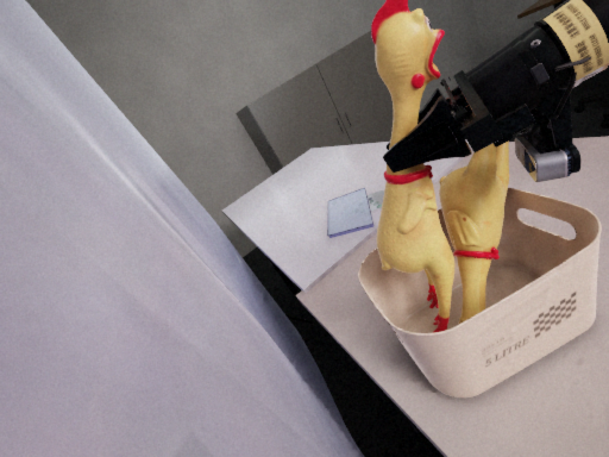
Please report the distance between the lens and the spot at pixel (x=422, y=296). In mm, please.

469 millimetres

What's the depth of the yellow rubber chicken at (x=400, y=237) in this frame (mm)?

307 millimetres

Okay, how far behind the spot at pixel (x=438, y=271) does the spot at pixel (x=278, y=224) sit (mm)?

766 millimetres

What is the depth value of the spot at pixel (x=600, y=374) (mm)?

304 millimetres

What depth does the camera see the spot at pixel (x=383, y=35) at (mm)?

239 millimetres

